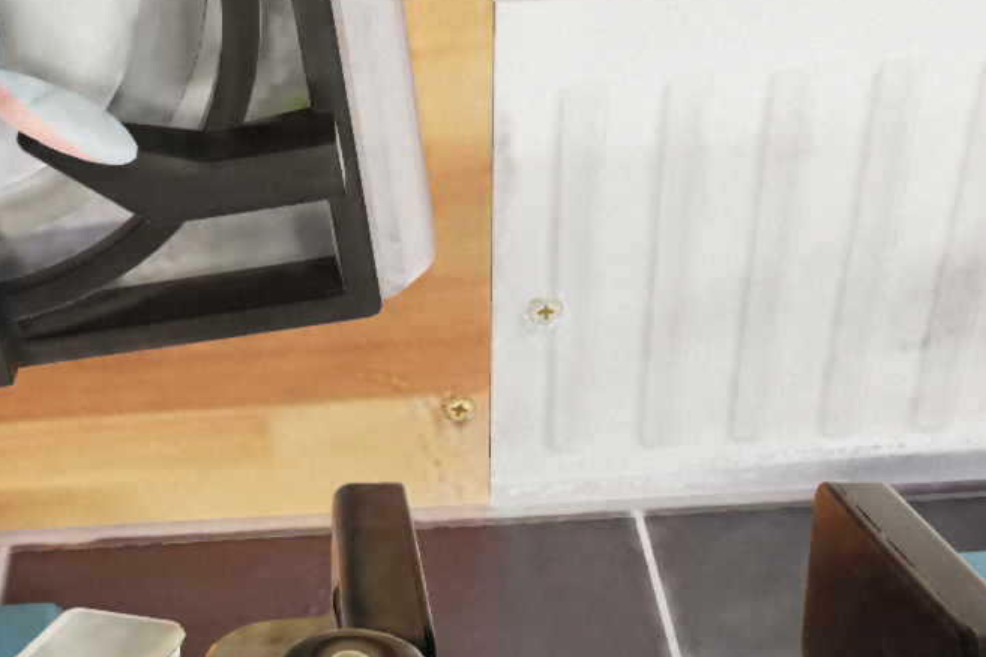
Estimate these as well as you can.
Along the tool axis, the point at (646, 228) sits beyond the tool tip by 13 cm.
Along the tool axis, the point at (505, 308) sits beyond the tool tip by 14 cm.
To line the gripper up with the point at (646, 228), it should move 3 cm right and 0 cm up.
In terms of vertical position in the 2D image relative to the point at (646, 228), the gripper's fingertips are further down.
